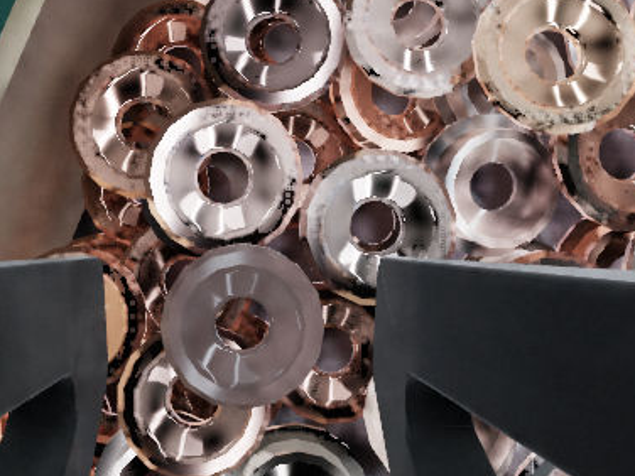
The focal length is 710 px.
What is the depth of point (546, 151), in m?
0.100
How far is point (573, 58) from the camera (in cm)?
10.6
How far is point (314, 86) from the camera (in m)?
0.099
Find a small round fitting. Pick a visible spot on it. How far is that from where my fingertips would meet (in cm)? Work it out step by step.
Where the fingertips would meet: pixel (240, 315), depth ≈ 7.8 cm
Small round fitting: pixel (277, 282), depth ≈ 9.3 cm
Ahead = object depth − fingertip depth = 9.3 − 7.8 = 1.5 cm
Right of the fingertips ≈ 0.5 cm
Down from the fingertips ≈ -0.1 cm
Straight-line distance = √(ahead² + right² + down²) = √(1.5² + 0.5² + (-0.1)²) = 1.6 cm
